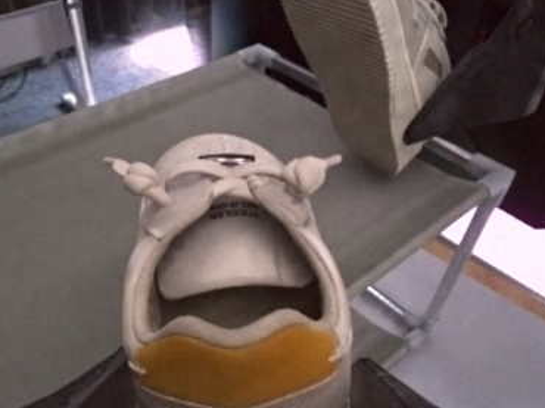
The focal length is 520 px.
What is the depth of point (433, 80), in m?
0.296
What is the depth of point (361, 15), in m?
0.246
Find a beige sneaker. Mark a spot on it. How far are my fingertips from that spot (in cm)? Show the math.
Where the fingertips would meet: pixel (241, 350), depth ≈ 14.3 cm
Beige sneaker: pixel (249, 239), depth ≈ 15.3 cm
Forward = object depth - fingertip depth = 15.3 - 14.3 = 1.0 cm
Right of the fingertips ≈ 0.3 cm
Down from the fingertips ≈ -3.1 cm
Straight-line distance = √(forward² + right² + down²) = √(1.0² + 0.3² + (-3.1)²) = 3.3 cm
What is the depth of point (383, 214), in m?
0.335
